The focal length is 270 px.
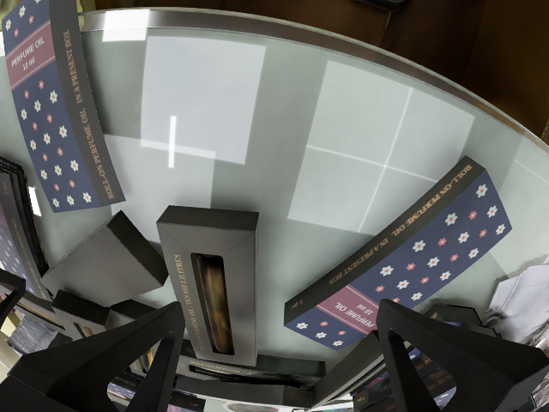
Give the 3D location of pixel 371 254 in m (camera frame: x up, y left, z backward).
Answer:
(-0.029, -0.059, -0.152)

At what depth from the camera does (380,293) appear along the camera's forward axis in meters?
0.156

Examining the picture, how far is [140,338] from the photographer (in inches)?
2.81

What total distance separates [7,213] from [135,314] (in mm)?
154

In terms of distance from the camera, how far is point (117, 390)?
0.274m

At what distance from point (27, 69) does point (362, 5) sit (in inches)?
33.32

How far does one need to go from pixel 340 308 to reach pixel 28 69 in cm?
26.9

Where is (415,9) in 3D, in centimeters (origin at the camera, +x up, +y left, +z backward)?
(48.4, -34.7, -45.9)

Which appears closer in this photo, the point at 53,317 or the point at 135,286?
the point at 135,286

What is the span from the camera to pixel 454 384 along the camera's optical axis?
146 mm

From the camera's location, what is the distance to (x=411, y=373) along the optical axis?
8.0 cm

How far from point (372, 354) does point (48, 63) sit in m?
0.301

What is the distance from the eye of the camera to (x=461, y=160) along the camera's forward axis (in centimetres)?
12.8

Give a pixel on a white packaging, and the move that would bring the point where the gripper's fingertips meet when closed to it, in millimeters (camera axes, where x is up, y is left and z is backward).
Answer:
(522, 299), offset (-54, -270, -77)

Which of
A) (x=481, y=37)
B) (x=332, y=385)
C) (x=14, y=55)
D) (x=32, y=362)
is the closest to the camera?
(x=32, y=362)

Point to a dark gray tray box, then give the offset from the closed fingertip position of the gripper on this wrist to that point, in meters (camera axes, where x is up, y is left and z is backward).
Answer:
(231, 244), offset (0.027, 0.027, -0.034)

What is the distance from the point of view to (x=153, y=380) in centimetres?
8.1

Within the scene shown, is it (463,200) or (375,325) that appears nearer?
(463,200)

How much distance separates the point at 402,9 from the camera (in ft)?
1.748

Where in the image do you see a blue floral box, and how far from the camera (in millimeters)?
[27, 42], 95 millimeters
